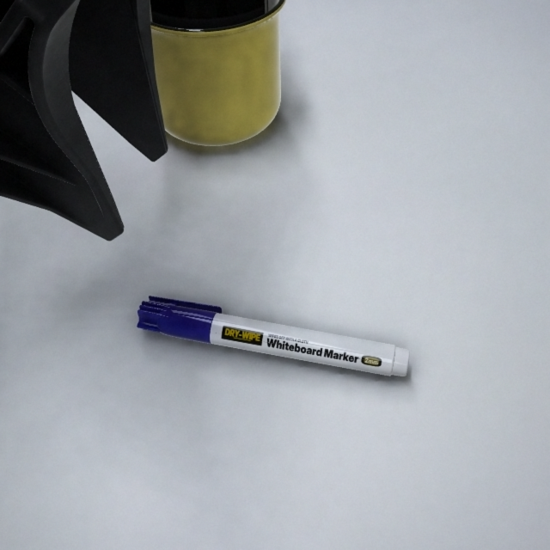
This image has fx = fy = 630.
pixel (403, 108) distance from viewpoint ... 17.5 inches
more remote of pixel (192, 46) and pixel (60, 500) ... pixel (192, 46)
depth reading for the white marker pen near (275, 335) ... 11.6 inches
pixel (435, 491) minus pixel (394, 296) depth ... -2.8 inches
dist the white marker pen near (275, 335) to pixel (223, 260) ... 2.8 inches
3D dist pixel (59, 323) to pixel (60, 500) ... 3.7 inches
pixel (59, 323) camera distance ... 12.6 inches
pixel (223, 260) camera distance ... 13.7 inches
